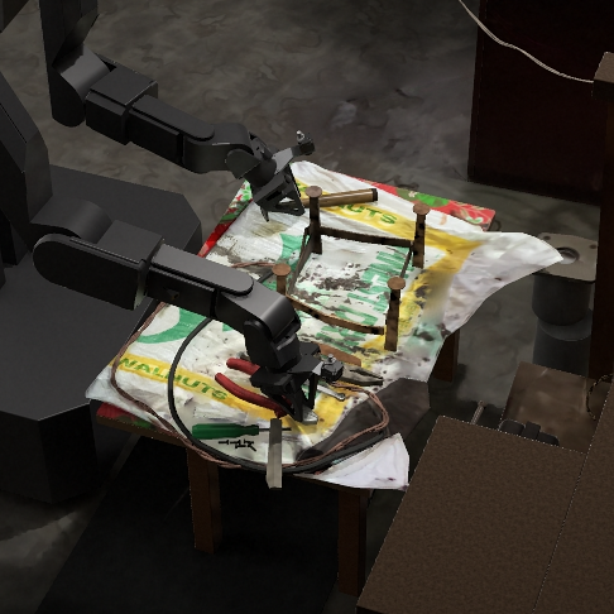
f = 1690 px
Of pixel column 272, row 187 and the grey flat file at column 277, row 483, the lower depth value goes to the grey flat file at column 277, row 483.
Measured in 3D, the distance from the wooden handled hammer at column 348, row 200 to the black cable at column 169, row 397 is fifty-four centimetres.
The estimated distance from the dark cloth at column 411, row 394 to the brown twisted wire at column 167, row 426 is thirty-eight centimetres.
The wooden handled hammer at column 348, row 200 is at a depth of two hundred ninety-two centimetres.
Looking through the camera, pixel column 154, row 363 is about two hundred sixty-six centimetres away.
